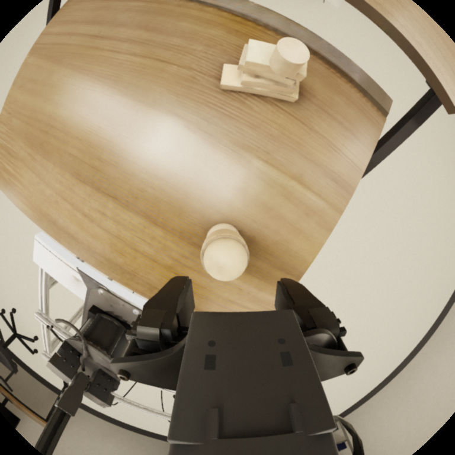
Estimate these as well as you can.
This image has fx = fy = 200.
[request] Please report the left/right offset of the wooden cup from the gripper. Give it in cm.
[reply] Should be 0.4 cm to the left.
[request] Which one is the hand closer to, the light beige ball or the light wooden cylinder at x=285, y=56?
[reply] The closer one is the light beige ball.
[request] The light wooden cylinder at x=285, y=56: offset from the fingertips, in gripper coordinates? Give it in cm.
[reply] In the end effector's own frame, reaching the light wooden cylinder at x=285, y=56 takes a move of 4.2 cm to the right, 16.9 cm up and 4.7 cm forward.
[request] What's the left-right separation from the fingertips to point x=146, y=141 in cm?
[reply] From here, 10.0 cm to the left.
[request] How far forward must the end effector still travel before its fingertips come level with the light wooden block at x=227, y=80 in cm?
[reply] It's 11.8 cm.
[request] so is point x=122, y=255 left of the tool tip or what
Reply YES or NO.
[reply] YES
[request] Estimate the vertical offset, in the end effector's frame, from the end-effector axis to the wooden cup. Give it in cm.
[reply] Looks like 1.2 cm up.
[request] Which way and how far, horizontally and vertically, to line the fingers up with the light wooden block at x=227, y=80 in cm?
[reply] Roughly 0.4 cm to the left and 17.3 cm up.
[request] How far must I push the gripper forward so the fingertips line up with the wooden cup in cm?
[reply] 7.4 cm forward.
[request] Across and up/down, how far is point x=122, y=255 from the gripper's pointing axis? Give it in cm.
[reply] To center point x=122, y=255 on the tool axis, the gripper moves 14.4 cm to the left and 3.5 cm down.
